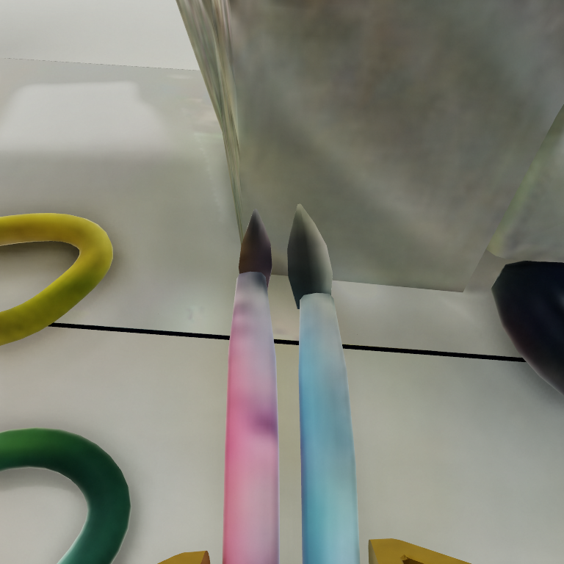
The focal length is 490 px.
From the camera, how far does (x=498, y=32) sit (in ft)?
0.37

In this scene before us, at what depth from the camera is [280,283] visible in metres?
0.19

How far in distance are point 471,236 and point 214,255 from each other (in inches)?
3.84

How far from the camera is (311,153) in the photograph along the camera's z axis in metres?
0.15

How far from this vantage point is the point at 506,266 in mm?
177

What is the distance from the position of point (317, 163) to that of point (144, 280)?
8.4 centimetres

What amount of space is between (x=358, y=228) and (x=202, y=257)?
6.6 centimetres

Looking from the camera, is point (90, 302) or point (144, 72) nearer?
point (90, 302)

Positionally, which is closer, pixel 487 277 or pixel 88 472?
pixel 88 472

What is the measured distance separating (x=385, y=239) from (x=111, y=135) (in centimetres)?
15.5

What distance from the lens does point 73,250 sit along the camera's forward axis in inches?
7.81

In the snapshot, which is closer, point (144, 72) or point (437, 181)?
point (437, 181)

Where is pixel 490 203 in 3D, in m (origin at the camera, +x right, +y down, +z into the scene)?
(0.066, -0.025, 0.155)

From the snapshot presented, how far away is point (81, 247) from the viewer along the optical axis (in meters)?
0.19

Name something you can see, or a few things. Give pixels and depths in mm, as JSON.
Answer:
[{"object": "pink blue utensils", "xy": [324, 391], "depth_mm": 99}]

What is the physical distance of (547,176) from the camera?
0.478ft

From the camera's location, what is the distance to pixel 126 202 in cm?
21.7

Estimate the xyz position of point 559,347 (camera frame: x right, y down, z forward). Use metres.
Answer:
(0.087, 0.021, 0.154)
